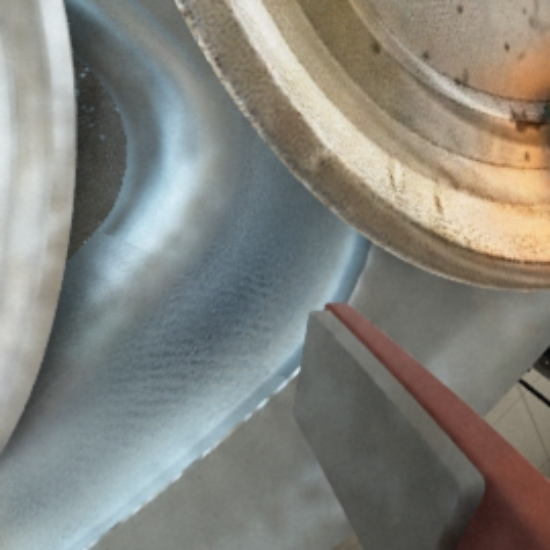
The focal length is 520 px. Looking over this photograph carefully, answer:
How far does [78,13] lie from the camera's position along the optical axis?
7.90 inches

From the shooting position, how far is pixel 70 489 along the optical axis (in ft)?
0.582

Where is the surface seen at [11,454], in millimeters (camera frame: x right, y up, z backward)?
(-131, -92, -225)

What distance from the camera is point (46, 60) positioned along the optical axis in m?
0.182

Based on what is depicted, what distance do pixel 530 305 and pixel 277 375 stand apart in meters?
0.100

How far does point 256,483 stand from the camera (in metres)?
0.170

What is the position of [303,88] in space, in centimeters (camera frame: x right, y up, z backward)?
(0.8, 4.3, -11.5)

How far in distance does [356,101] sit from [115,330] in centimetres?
15.9

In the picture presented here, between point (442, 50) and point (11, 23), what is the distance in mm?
166

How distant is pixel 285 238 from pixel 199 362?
0.179ft

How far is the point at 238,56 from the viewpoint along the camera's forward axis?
0.098 meters

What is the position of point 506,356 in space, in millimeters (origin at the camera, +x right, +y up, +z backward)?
(87, -28, -179)

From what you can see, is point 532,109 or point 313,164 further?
point 532,109

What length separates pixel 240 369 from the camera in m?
0.168

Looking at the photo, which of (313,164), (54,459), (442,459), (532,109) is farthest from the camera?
(54,459)

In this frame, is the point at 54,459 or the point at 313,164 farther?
the point at 54,459

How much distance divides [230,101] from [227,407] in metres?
0.128

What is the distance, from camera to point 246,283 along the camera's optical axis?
0.196 metres

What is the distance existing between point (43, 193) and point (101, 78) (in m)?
0.061

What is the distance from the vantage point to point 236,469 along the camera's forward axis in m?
0.165

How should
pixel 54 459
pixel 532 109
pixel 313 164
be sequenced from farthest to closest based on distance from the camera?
pixel 54 459 → pixel 532 109 → pixel 313 164

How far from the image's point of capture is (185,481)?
16.1cm
